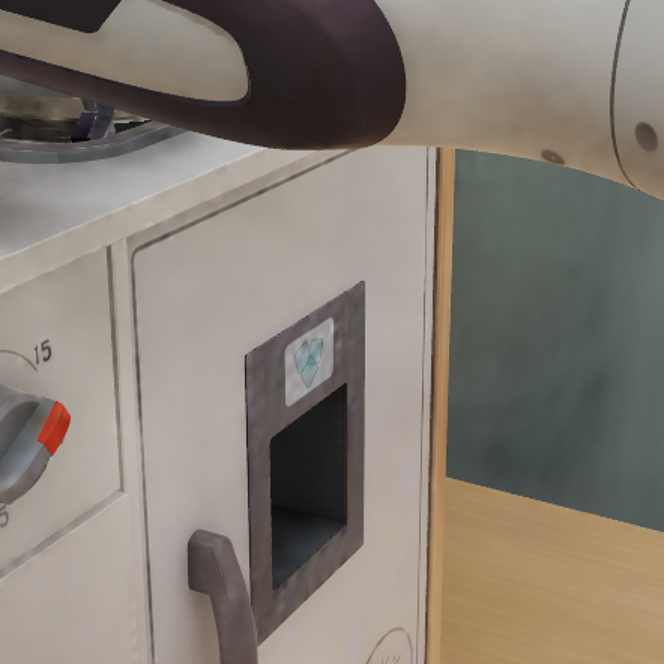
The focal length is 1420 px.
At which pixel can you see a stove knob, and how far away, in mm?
(12, 442), 492 mm

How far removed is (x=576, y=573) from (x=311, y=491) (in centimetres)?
46.6

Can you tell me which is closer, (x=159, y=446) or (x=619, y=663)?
(x=159, y=446)

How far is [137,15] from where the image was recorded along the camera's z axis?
0.35 metres

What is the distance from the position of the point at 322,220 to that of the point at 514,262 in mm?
1049

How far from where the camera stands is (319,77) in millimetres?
332

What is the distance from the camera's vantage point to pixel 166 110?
14.55 inches

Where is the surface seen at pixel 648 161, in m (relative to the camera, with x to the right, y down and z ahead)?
(0.073, -0.039, 0.323)

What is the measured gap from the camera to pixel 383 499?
0.82 m

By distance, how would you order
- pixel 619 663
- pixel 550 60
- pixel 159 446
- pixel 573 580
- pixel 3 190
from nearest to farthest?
pixel 550 60 → pixel 3 190 → pixel 159 446 → pixel 619 663 → pixel 573 580

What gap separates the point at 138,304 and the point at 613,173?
0.897 feet

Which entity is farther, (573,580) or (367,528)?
(573,580)

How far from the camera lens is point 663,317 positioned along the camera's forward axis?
1.96 m

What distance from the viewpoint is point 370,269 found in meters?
0.75

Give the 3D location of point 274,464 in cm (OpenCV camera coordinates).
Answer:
(-3.2, 7.3, 79.0)

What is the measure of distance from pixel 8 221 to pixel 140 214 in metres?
0.05

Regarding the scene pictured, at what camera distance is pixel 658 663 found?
106.4 cm

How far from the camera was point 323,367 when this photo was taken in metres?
0.72
